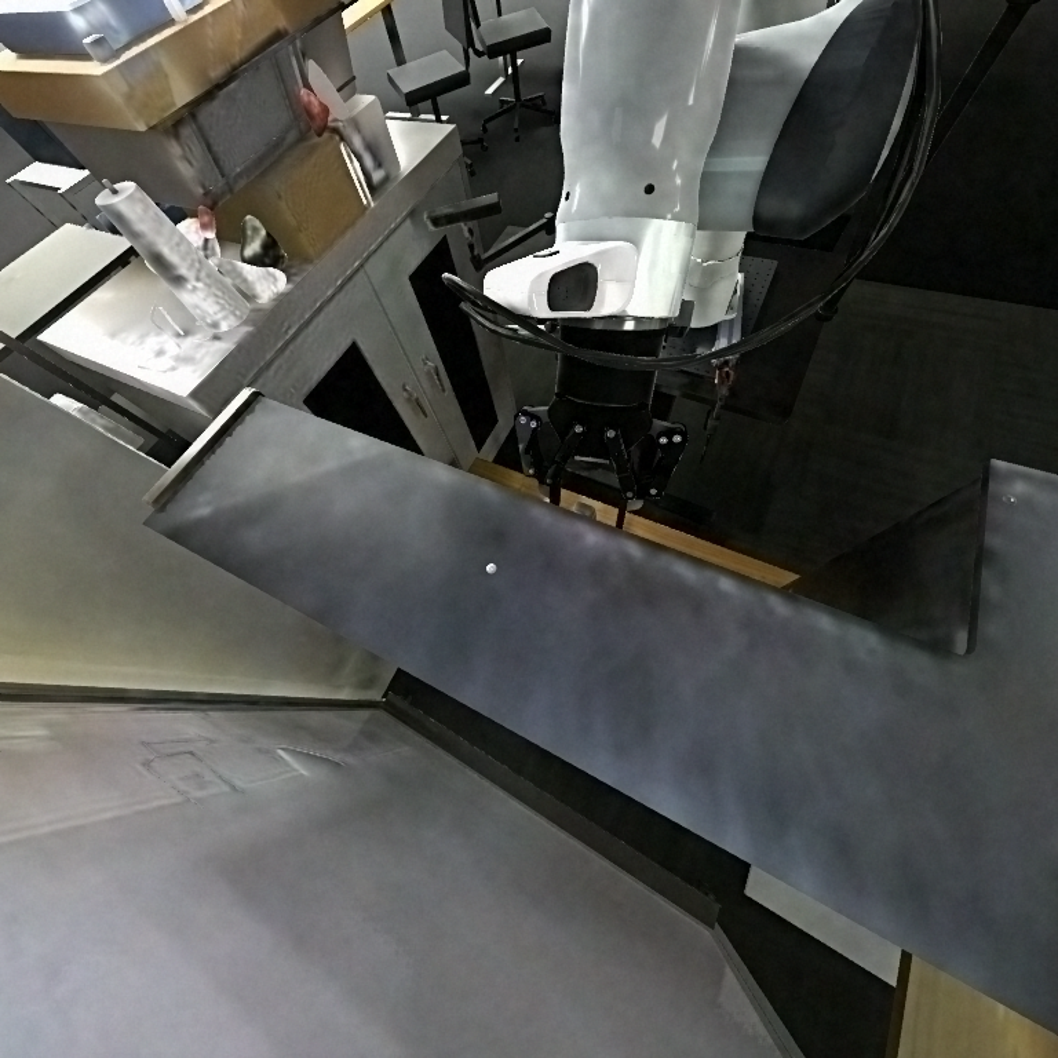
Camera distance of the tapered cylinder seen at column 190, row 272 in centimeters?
61.5cm
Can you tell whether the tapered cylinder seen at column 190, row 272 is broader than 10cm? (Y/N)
N
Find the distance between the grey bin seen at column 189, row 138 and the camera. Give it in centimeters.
55.5cm
